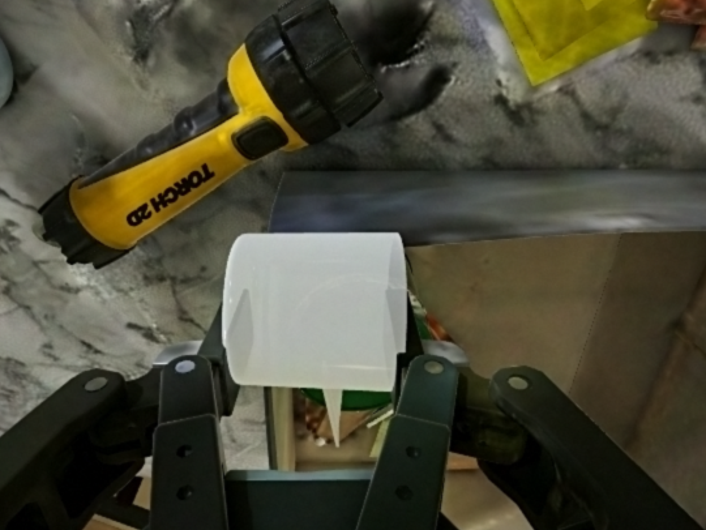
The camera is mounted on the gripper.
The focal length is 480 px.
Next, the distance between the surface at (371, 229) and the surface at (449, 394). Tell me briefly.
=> The estimated distance from the surface at (449, 394) to the surface at (371, 229) is 12.4 cm.
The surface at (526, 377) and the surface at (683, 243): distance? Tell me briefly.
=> The surface at (526, 377) and the surface at (683, 243) are 30.8 cm apart.
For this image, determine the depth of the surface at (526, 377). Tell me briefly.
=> The surface at (526, 377) lies at roughly 11.1 cm from the camera.
